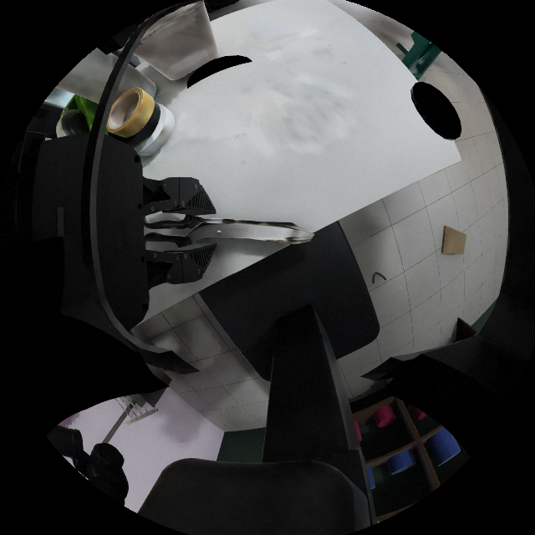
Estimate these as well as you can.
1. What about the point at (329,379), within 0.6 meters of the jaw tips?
Yes.
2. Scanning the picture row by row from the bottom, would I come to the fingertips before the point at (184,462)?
No.
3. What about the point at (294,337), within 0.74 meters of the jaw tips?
Yes.
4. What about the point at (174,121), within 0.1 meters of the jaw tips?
No.
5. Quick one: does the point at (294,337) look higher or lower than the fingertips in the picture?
Lower.
